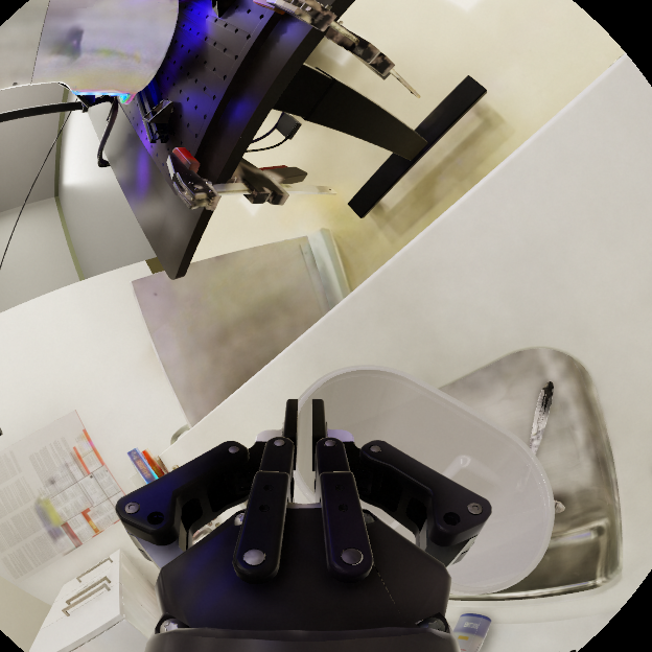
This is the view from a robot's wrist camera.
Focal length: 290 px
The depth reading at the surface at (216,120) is 24.3 cm.
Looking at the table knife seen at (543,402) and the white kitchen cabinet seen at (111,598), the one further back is the white kitchen cabinet.
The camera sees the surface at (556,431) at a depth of 27.7 cm.
